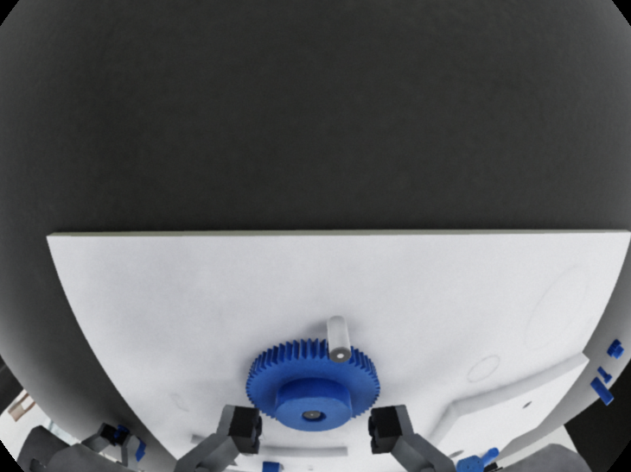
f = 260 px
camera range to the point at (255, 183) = 0.087 metres
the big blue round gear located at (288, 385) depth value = 0.098 metres
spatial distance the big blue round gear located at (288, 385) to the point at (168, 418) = 0.124 metres
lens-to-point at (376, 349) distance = 0.106 metres
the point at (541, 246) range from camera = 0.090 metres
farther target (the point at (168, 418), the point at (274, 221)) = the point at (168, 418)
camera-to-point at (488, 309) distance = 0.101 metres
